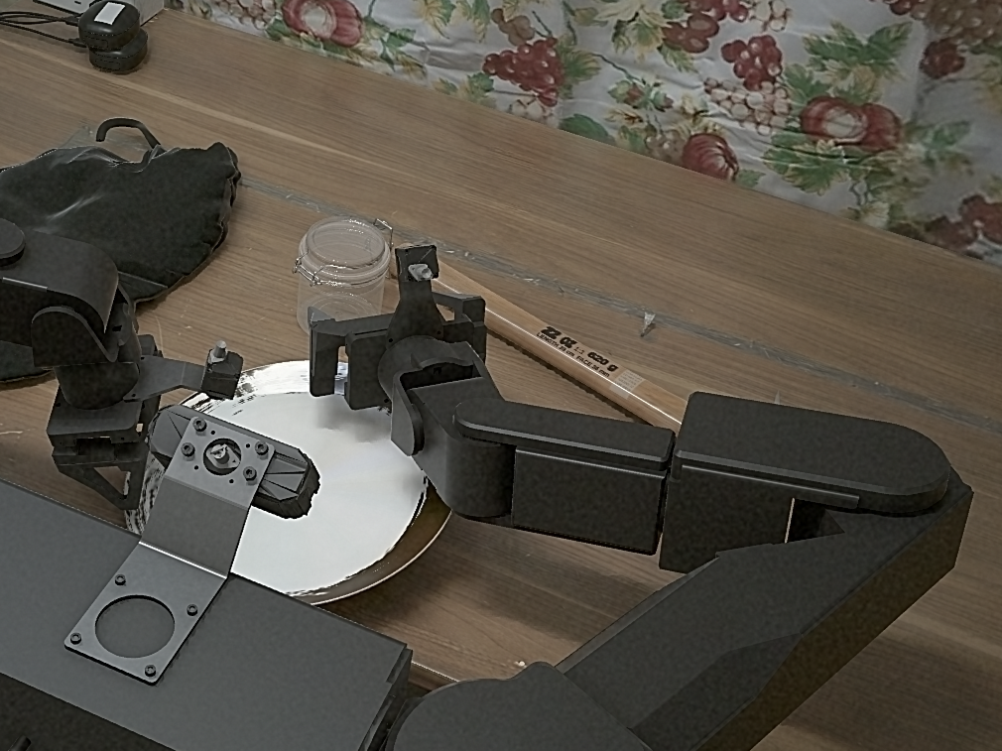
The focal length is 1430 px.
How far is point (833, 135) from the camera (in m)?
1.44
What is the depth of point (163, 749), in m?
0.68
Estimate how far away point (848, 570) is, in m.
0.83
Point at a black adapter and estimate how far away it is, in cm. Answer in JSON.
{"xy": [100, 26], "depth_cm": 154.0}
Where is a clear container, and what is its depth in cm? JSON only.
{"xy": [350, 274], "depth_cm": 121.6}
